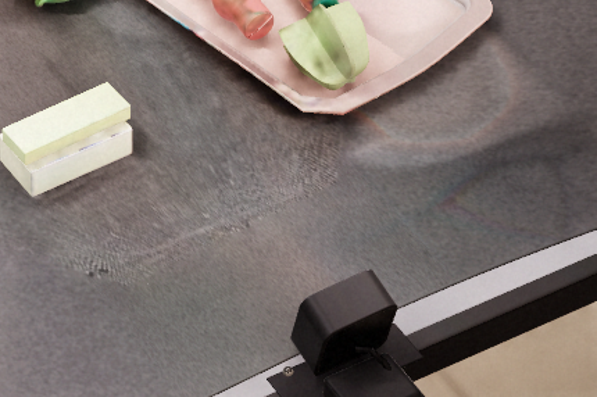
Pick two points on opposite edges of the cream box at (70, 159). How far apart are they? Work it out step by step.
Actual size ≈ 7.4 cm
Endpoints: (5, 166), (131, 153)
Size in the image = √((131 − 5)² + (166 − 153)²) = 127 px
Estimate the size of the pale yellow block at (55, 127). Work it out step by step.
Actual size ≈ 7.3 cm
Endpoints: (9, 148), (122, 98)
Size in the image = √((122 − 9)² + (148 − 98)²) = 124 px
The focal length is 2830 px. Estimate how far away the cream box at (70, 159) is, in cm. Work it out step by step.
Distance = focal length × actual size / size in the image = 2830 × 7.4 / 127 = 164.9 cm
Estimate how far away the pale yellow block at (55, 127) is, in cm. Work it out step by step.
Distance = focal length × actual size / size in the image = 2830 × 7.3 / 124 = 166.6 cm
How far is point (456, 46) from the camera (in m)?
1.701
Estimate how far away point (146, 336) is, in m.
1.533
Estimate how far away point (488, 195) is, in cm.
161.8
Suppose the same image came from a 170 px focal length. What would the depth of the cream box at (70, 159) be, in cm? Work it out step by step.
Distance = focal length × actual size / size in the image = 170 × 7.4 / 127 = 9.9 cm
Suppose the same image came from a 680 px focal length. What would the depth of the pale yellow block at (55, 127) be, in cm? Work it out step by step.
Distance = focal length × actual size / size in the image = 680 × 7.3 / 124 = 40.0 cm
